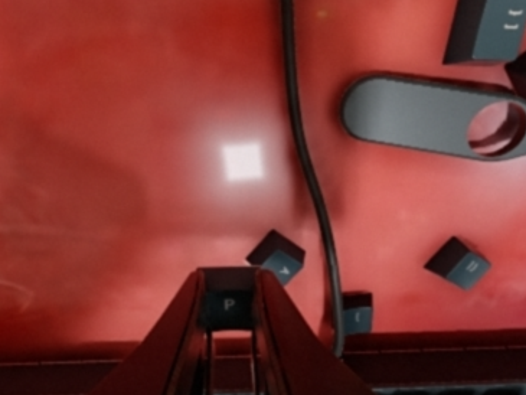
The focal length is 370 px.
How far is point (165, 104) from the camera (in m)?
0.128
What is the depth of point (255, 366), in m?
0.089
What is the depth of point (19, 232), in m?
0.146
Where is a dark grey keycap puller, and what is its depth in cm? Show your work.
Position in the image: (405, 120)
Endpoints: (515, 158), (525, 99)
Apparent size = √((525 - 515)² + (158 - 99)²) = 60 px
True size ≈ 1.9 cm
Depth = focal length × true size / apparent size = 370 × 1.9 / 60 = 11.7 cm
